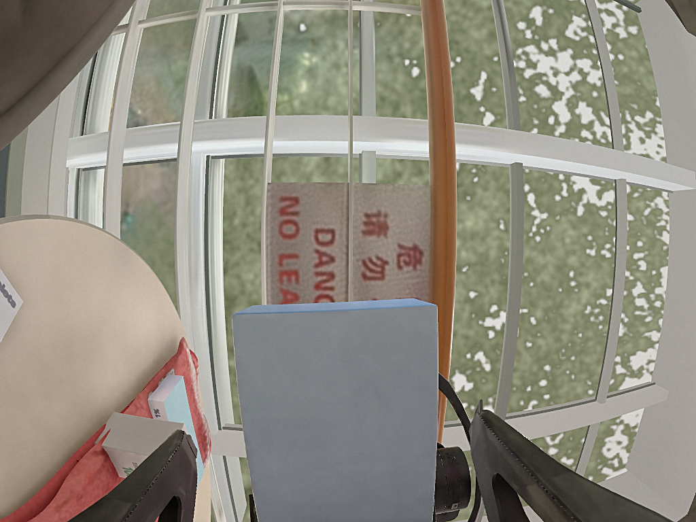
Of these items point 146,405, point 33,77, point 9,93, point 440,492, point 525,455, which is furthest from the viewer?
point 33,77

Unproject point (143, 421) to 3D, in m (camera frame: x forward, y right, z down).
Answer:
(0.252, -0.177, 0.139)

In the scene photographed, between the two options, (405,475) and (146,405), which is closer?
(405,475)

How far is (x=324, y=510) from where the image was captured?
0.079 m

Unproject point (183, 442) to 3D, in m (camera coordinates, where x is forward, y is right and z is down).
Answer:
(0.085, -0.046, 0.051)

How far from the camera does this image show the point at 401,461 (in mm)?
81

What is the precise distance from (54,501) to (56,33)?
25.33 inches

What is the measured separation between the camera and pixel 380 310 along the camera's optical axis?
8.2cm

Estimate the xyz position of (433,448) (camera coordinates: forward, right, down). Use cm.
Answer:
(8.1, 2.2, 4.8)

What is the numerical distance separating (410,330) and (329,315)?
0.019m

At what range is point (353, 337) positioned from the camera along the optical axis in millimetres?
81

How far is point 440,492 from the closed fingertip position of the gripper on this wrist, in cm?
19.2

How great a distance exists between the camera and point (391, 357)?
8.1 cm

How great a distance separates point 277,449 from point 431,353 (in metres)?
0.045

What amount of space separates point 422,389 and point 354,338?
21 mm

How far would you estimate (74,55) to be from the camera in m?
0.407

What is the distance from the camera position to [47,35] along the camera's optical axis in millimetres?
350

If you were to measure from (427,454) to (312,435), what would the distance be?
30 millimetres

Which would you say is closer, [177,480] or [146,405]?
[177,480]

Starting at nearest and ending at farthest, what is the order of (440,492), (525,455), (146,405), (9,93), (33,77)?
(525,455)
(440,492)
(146,405)
(9,93)
(33,77)

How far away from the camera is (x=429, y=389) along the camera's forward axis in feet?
0.268

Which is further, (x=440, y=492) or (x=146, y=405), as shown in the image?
(x=146, y=405)

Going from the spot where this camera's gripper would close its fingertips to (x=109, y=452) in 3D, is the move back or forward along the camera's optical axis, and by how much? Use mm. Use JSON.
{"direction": "forward", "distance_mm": 124}

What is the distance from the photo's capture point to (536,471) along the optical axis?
6.2 centimetres

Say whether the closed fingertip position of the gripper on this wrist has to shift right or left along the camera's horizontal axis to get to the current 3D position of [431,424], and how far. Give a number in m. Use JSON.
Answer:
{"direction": "right", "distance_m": 0.026}

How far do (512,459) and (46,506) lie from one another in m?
0.283

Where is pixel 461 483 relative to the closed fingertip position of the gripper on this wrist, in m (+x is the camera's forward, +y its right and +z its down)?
(0.131, 0.091, 0.117)
